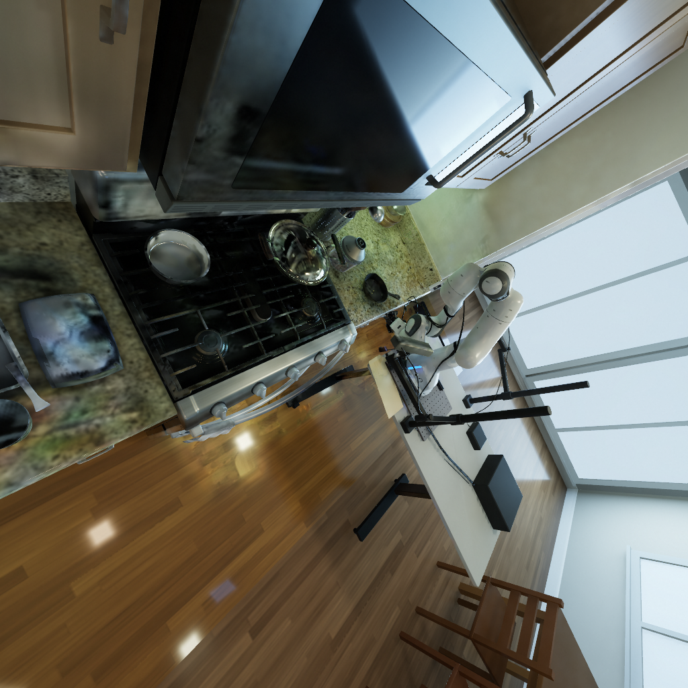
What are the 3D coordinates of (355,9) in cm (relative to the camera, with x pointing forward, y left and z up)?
(27.8, -1.0, 31.4)

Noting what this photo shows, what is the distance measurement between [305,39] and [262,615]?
2.227 meters

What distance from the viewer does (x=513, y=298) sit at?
1.108m

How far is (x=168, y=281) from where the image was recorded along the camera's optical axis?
0.853 metres

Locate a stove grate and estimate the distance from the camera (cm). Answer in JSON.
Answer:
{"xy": [150, 344], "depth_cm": 80.9}

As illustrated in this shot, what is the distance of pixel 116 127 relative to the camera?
1.158 ft

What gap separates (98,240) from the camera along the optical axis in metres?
0.800

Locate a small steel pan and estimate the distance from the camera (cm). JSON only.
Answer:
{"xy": [181, 264], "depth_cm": 90.7}

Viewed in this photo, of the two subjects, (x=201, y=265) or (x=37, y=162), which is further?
(x=201, y=265)

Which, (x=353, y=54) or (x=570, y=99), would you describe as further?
(x=570, y=99)

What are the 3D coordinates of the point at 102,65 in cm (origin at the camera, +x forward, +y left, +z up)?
(29.0, 23.7, 27.3)

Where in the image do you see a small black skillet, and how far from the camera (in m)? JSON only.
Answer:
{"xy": [377, 291], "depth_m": 1.518}

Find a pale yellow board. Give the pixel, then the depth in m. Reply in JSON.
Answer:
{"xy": [388, 388], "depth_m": 1.422}

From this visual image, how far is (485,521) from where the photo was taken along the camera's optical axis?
160.2 centimetres

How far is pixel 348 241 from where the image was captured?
4.185 feet

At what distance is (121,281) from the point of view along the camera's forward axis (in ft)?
2.649

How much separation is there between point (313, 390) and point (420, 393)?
0.831 metres

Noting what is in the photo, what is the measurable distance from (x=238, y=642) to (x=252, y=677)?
0.190 metres

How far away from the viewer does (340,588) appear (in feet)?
6.233

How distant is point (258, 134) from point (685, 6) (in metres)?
1.124
